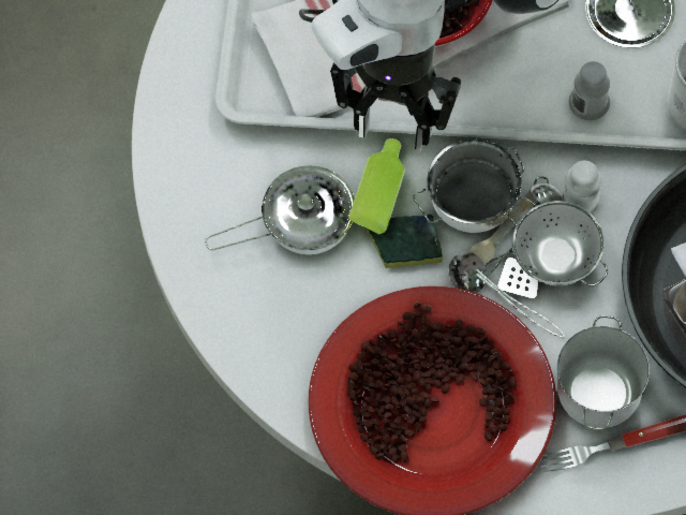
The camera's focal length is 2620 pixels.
please estimate depth for the red plate located at (447, 452)
Use meters. Number only.
Answer: 2.73
Which of the steel pot located at (467, 197) and the surface at (72, 487) is at the front, depth-wise?
Answer: steel pot located at (467, 197)
What distance separates the green bottle located at (370, 211) from the camera (meters)? Number only.
Answer: 2.80
Range to the steel cup located at (591, 391) (meters)? Number only.
Answer: 2.76
Tell me how far into the scene the small steel bowl located at (554, 251) sits, measured from the camera. Use meters. Number only.
Answer: 2.81
How do the surface at (12, 93) and the surface at (573, 270) compare, which is closer to the camera?
Answer: surface at (573, 270)
Compute the norm of the vector from the steel pot located at (467, 197) to the small steel bowl located at (554, 251). Use meters. Number only.
Answer: 0.11
Does the gap between the lens and the surface at (566, 87) exceed 1.4 meters?
Answer: yes
